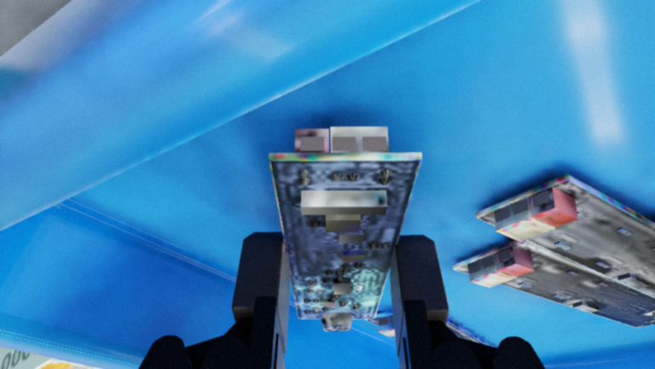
Prompt: Work out how far the circuit board seen at 335,199 is from the camera's viewpoint. (in inches)
Response: About 3.5 in.

Prompt: What depth does the camera see the spot at pixel 55,0 at in inches?
Response: About 3.6 in.

Prompt: So how far is the spot at pixel 124,296 from the circuit board seen at 335,199 in inches?
Response: About 2.7 in.

Prompt: The spot at pixel 73,338 — depth in inches?
Response: About 4.7 in.

Prompt: Could you estimate how far the spot at pixel 628,358 is from the camera in inches?
Response: About 8.6 in.

